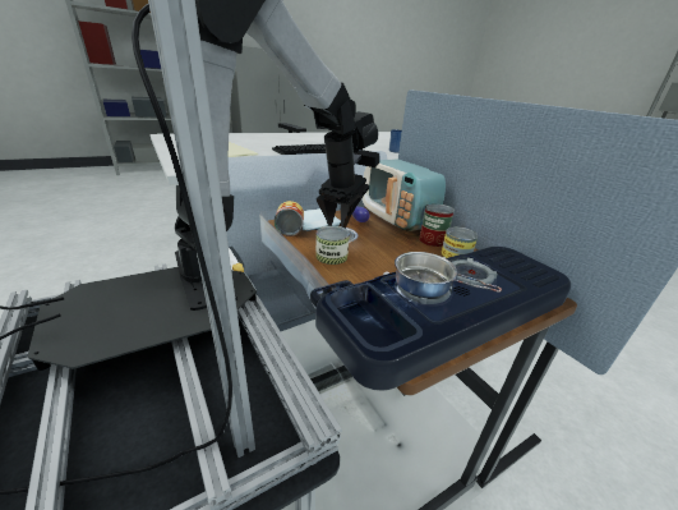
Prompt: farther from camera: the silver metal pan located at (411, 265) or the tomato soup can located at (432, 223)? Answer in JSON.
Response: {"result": "tomato soup can"}

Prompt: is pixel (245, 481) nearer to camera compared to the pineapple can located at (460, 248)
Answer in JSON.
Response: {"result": true}

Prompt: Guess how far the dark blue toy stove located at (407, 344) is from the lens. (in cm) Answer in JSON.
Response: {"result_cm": 40.9}

